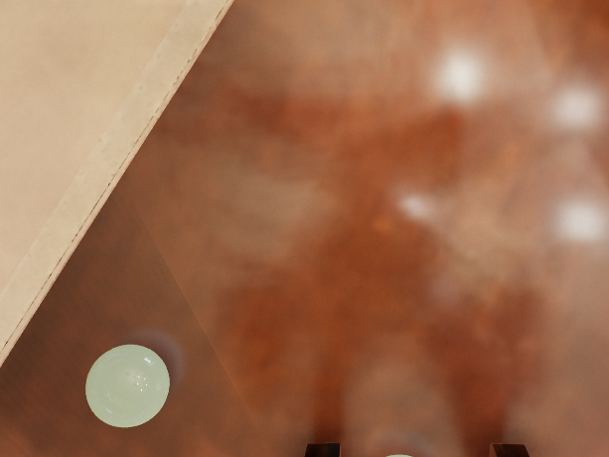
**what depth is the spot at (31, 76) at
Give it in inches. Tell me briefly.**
4.0 inches, roughly.

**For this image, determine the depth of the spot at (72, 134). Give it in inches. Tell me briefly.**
About 4.1 inches.

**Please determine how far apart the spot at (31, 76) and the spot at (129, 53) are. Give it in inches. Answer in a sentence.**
I'd say 0.8 inches.

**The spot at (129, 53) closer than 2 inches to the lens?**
no

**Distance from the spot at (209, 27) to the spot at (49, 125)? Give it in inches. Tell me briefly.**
Just about 1.5 inches.

